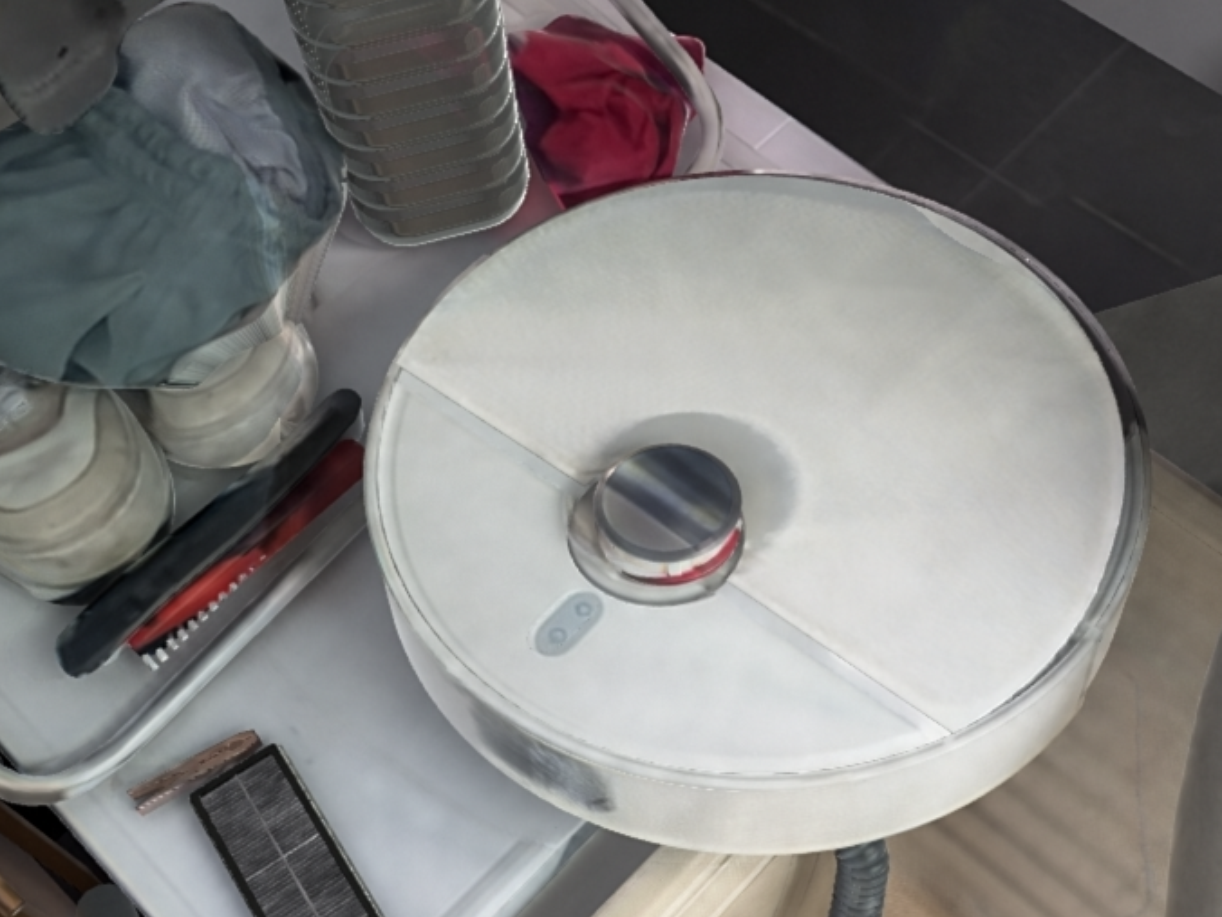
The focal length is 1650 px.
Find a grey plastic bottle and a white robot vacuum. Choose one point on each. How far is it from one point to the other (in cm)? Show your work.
Grey plastic bottle: pixel (369, 22), depth ≈ 76.4 cm
White robot vacuum: pixel (629, 500), depth ≈ 69.9 cm
Difference in the image plane ≈ 25.3 cm
Depth difference = 76.4 − 69.9 = 6.5 cm
Straight-line distance = √(difference in the image plane² + depth difference²) = √(25.3² + 6.5²) = 26.1 cm
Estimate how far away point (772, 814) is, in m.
0.658
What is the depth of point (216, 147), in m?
0.782
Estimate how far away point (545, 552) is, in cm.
70.9
